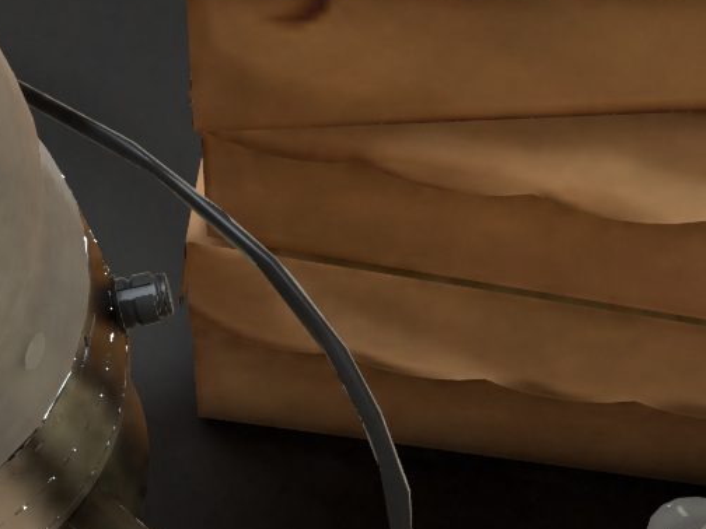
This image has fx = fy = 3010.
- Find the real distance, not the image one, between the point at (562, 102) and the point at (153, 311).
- approx. 15.7 cm
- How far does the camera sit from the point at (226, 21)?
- approx. 65.2 cm
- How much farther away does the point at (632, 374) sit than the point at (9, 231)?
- approx. 33.4 cm
